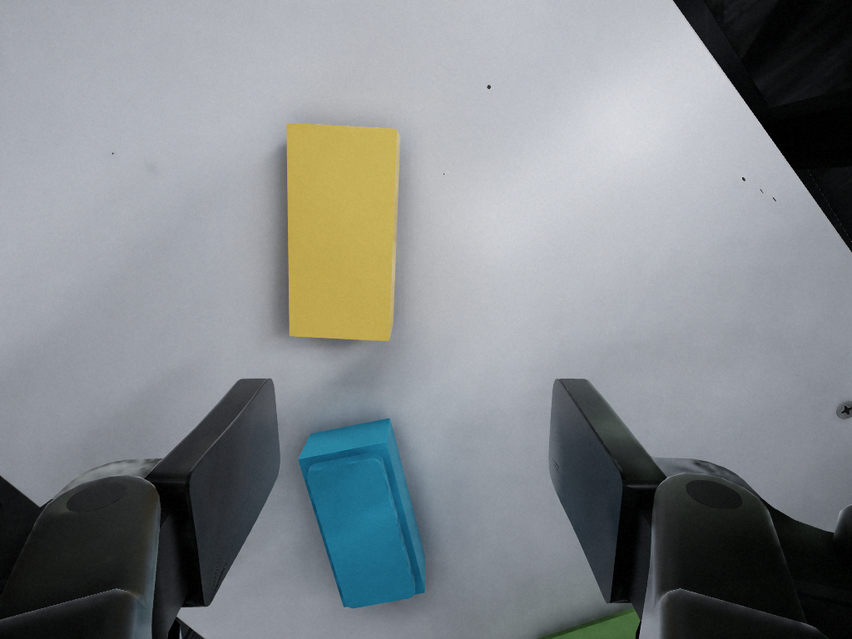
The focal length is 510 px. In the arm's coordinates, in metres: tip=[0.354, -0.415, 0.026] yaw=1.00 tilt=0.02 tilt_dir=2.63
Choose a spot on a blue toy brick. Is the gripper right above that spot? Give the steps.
Blue toy brick: at (367, 511)
Where the gripper would land: (419, 323)
Error right in the image ~ -0.018 m
Error up in the image ~ -0.061 m
Image right, in the arm's axes = (cos(yaw), sin(yaw)) = (cos(1.00), sin(1.00)) = (0.540, 0.841)
Image up, in the arm's axes = (-sin(yaw), cos(yaw)) = (-0.841, 0.540)
Move = error right * image right + error up * image up = -0.018 * (0.540, 0.841) + (-0.061) * (-0.841, 0.540) = (0.042, -0.048) m
New position = tip + move = (0.354, -0.415) + (0.042, -0.048) = (0.396, -0.463) m
Length of the move = sqrt(0.042**2 + (-0.048)**2) = 0.064 m
Lined up (within 0.02 m)? 0.064 >= 0.02, so no
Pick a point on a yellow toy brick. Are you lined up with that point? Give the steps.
Yellow toy brick: at (358, 301)
Where the gripper would land: (419, 323)
Error right in the image ~ -0.019 m
Error up in the image ~ 0.014 m
Image right, in the arm's axes = (cos(yaw), sin(yaw)) = (cos(1.00), sin(1.00)) = (0.540, 0.841)
Image up, in the arm's axes = (-sin(yaw), cos(yaw)) = (-0.841, 0.540)
Move = error right * image right + error up * image up = -0.019 * (0.540, 0.841) + 0.014 * (-0.841, 0.540) = (-0.022, -0.008) m
New position = tip + move = (0.354, -0.415) + (-0.022, -0.008) = (0.332, -0.423) m
Length of the move = sqrt((-0.022)**2 + (-0.008)**2) = 0.023 m
Lined up (within 0.02 m)? 0.023 >= 0.02, so no
